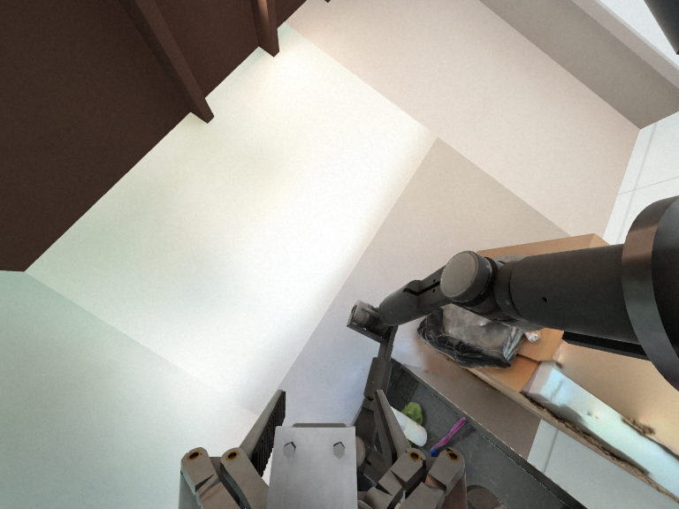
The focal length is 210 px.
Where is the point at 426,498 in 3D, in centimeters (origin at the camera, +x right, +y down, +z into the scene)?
(3.6, 10.0, 8.7)

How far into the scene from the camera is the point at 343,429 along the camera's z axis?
72 mm

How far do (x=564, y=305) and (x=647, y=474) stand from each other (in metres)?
1.070

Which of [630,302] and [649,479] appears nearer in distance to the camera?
[630,302]

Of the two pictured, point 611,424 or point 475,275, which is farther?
point 611,424

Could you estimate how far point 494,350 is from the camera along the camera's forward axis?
0.786m

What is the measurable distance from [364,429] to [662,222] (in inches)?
24.54

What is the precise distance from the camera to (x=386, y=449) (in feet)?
0.418

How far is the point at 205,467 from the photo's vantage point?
0.331ft

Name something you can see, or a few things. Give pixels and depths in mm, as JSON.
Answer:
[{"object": "black plastic sack", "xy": [480, 355], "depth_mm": 782}]

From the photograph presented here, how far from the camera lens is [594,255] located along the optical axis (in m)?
0.224

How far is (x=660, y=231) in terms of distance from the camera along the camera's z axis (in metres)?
0.161

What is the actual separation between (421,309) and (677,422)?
1100mm

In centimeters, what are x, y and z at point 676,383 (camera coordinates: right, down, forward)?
(24.8, 9.5, 15.6)

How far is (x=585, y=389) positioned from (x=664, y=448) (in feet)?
1.111

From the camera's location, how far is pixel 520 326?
37.2 cm

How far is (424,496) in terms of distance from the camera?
0.088 metres

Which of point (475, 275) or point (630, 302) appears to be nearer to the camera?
point (630, 302)
